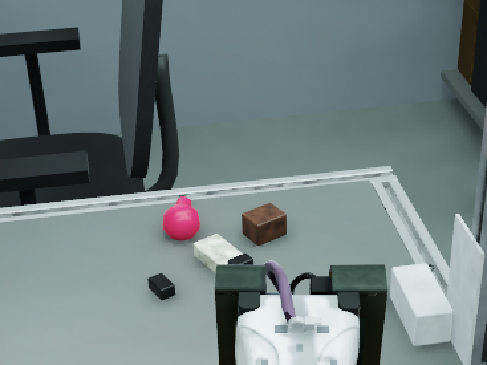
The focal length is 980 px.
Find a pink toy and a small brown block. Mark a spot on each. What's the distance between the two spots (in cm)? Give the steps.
Pink toy: at (178, 215), depth: about 133.3 cm
Small brown block: at (274, 222), depth: about 132.9 cm
Difference in the image plane: about 13.1 cm
Depth difference = 133.3 - 132.9 = 0.4 cm
Total distance = sqrt(difference in the image plane^2 + depth difference^2) = sqrt(13.1^2 + 0.4^2) = 13.1 cm
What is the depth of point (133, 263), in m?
1.309
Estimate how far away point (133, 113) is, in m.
1.782
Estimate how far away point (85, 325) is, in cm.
120.2
